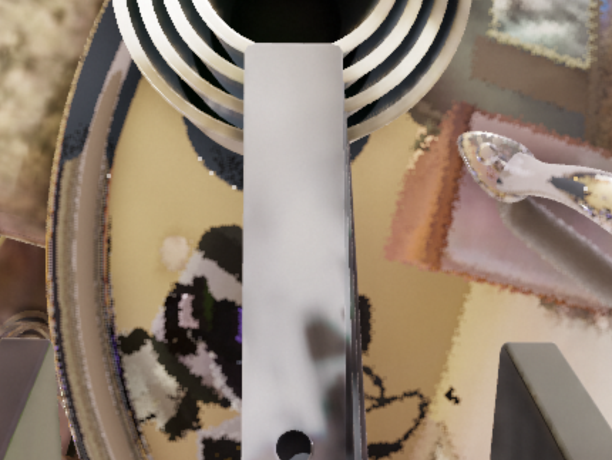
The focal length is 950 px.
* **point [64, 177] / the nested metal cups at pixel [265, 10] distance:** 67 mm
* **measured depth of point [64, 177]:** 244 mm
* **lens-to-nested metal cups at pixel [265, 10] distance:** 242 mm
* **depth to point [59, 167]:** 243 mm
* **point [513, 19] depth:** 271 mm
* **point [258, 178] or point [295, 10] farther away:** point [295, 10]
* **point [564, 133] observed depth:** 270 mm
